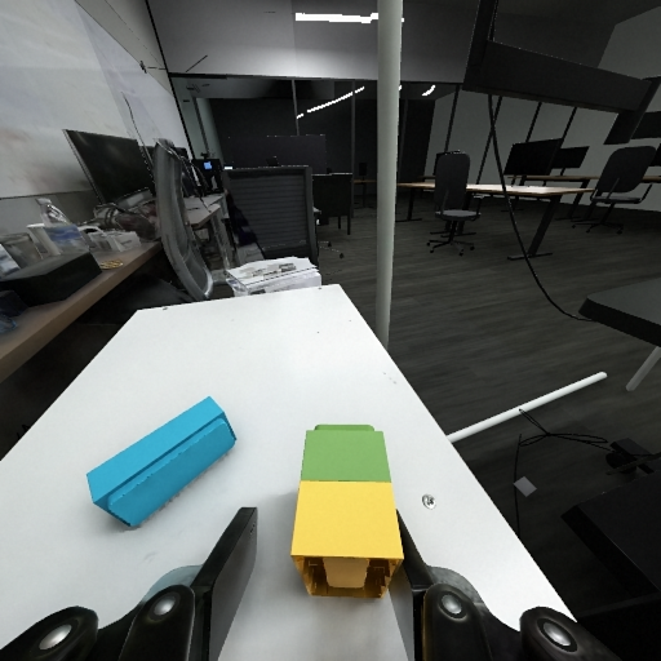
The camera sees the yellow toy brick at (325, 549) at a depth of 0.066 metres.
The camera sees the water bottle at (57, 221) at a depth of 0.660 metres.
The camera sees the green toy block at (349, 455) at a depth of 0.088 metres.
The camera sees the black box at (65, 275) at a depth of 0.570 metres.
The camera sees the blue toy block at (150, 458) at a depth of 0.121 metres.
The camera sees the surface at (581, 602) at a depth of 0.633 metres.
